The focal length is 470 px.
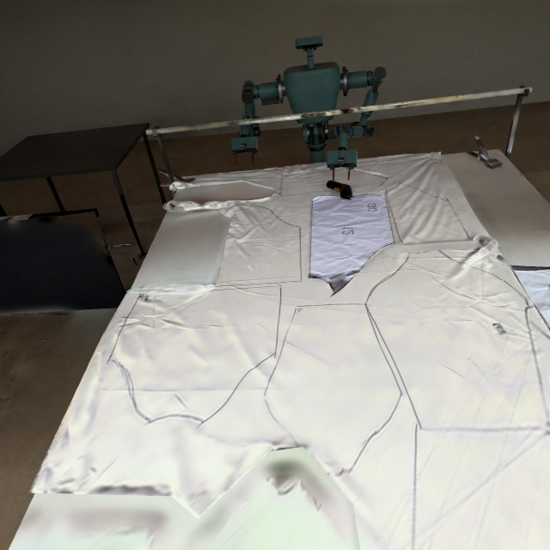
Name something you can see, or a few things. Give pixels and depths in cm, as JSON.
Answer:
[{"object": "large white fabric sheet", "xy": [174, 404], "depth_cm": 144.9}, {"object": "metal spring clamp", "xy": [479, 155], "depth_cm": 257.1}, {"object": "rusty white bar", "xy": [441, 100], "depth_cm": 241.7}]

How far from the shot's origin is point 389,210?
2238 mm

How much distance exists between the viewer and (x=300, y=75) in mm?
2684

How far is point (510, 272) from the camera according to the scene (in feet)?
5.766

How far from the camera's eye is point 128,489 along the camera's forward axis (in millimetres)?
1236

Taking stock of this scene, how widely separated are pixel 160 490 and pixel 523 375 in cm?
107.6

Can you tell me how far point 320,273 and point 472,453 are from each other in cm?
88.9

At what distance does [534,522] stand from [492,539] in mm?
106

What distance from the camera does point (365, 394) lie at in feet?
4.554

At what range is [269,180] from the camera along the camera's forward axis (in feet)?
8.862

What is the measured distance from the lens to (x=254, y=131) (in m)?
3.109

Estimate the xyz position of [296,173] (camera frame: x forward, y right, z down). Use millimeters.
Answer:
(2742, 123, -596)

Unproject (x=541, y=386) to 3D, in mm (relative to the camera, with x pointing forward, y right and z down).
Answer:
(1336, 762, 318)

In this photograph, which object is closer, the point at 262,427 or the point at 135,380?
the point at 262,427

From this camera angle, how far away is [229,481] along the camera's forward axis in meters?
1.219

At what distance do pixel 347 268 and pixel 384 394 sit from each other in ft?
2.098

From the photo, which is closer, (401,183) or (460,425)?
(460,425)

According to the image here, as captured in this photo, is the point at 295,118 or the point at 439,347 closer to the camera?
the point at 439,347
